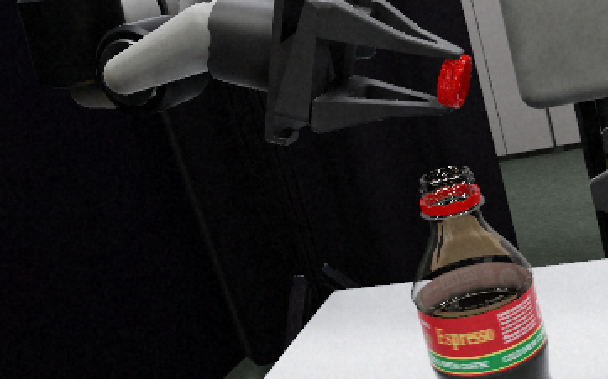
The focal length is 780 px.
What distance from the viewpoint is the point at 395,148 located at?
1.770 m

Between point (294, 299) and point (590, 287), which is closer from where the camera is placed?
point (590, 287)

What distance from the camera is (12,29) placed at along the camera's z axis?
1.643 meters

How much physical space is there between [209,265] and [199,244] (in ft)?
0.221

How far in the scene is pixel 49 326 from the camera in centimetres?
161.2

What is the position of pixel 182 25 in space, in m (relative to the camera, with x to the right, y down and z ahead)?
(-0.071, -0.096, 0.464)

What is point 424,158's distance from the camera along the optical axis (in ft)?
5.742

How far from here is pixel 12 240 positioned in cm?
155.9

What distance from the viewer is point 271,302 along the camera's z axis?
81.38 inches

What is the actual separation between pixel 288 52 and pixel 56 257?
1.364 metres

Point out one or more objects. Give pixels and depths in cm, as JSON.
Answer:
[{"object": "red bottle cap", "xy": [450, 72], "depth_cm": 42.5}]

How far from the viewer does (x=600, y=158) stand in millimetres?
850

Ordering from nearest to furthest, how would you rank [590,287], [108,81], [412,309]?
[108,81] < [590,287] < [412,309]

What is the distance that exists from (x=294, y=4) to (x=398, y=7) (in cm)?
122.4

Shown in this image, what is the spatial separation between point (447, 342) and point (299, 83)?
0.167 m

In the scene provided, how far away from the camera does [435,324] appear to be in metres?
0.374

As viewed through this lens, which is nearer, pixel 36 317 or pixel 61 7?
pixel 61 7

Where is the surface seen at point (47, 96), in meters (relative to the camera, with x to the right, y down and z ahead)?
(-0.537, -0.197, 1.704)
